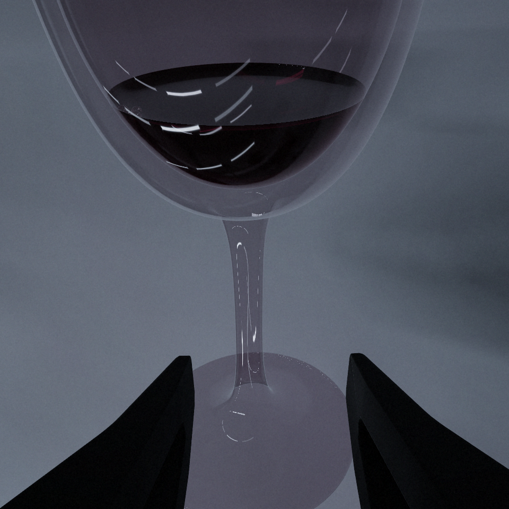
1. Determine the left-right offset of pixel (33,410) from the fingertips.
17.1cm left.
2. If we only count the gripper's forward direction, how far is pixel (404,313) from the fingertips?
4.7cm.
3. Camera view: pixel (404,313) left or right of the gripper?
Right.
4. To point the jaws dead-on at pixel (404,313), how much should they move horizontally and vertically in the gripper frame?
4.7cm right; 1.8cm down.
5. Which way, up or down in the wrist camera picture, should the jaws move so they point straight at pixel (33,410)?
Down.
